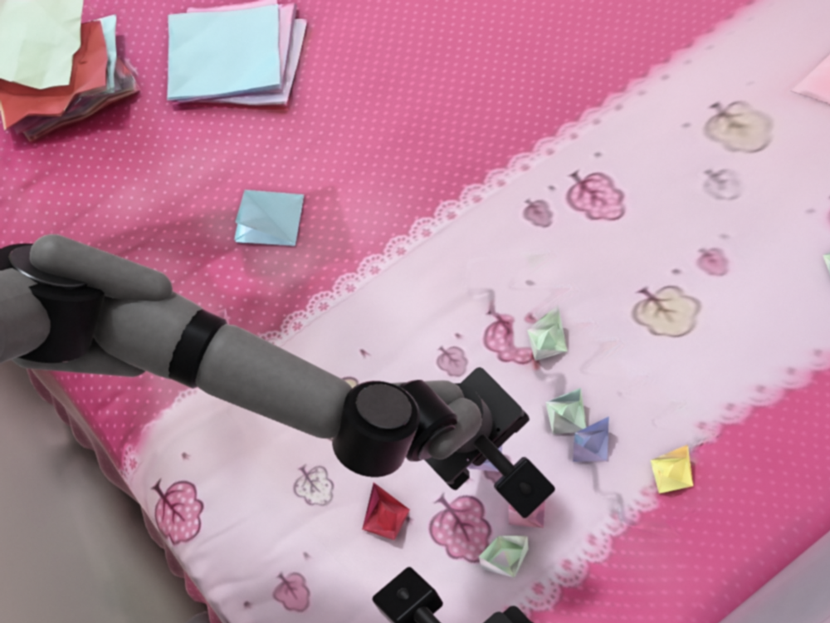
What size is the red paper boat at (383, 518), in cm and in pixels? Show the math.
Actual span ≈ 4.4 cm
Endpoints: (378, 534), (391, 495)
Span in the image = sqrt((391 - 378)^2 + (534 - 495)^2) = 41 px
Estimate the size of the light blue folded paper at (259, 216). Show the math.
Actual span ≈ 7.3 cm
Endpoints: (237, 215), (299, 220)
Span in the image = sqrt((299 - 237)^2 + (220 - 215)^2) = 62 px
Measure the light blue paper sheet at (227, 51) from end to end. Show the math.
Actual span ≈ 14.2 cm
Endpoints: (168, 57), (278, 46)
Span in the image = sqrt((278 - 168)^2 + (57 - 46)^2) = 111 px
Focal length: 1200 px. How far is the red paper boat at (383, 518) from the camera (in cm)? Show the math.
Depth = focal length * actual span / span in the image = 1200 * 4.4 / 41 = 128.8 cm
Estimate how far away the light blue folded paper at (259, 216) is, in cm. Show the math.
Depth = focal length * actual span / span in the image = 1200 * 7.3 / 62 = 141.3 cm
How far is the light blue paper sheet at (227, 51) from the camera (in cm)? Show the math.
Depth = focal length * actual span / span in the image = 1200 * 14.2 / 111 = 153.5 cm
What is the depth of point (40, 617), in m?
1.725
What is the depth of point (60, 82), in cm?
147.2
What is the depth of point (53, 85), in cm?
147.1
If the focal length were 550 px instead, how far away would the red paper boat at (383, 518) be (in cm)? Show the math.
Depth = focal length * actual span / span in the image = 550 * 4.4 / 41 = 59.0 cm
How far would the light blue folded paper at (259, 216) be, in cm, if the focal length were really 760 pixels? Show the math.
Depth = focal length * actual span / span in the image = 760 * 7.3 / 62 = 89.5 cm
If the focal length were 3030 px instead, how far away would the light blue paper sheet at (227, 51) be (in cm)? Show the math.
Depth = focal length * actual span / span in the image = 3030 * 14.2 / 111 = 387.6 cm
